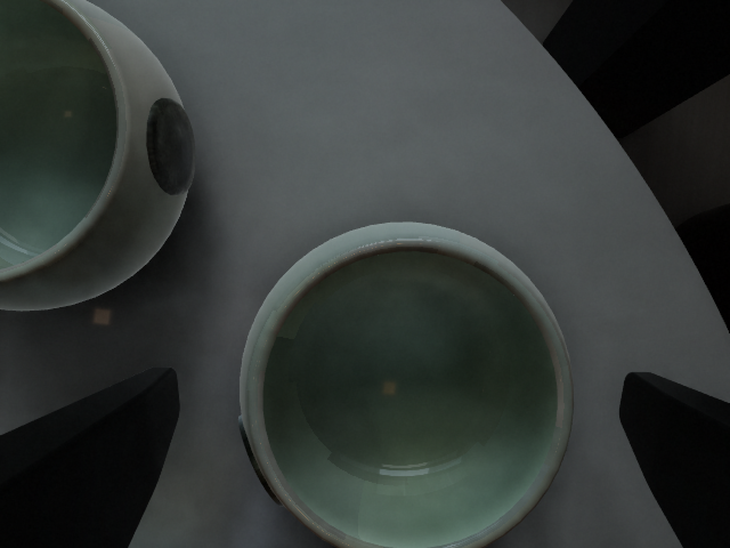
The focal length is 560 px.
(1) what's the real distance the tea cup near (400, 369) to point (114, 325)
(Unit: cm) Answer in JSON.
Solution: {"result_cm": 7.1}
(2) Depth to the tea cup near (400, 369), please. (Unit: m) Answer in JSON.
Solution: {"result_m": 0.136}
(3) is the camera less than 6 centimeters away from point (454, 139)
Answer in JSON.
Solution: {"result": false}
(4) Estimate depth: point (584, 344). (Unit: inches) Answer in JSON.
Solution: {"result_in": 5.5}
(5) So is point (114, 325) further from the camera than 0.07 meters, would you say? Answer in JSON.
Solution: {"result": true}
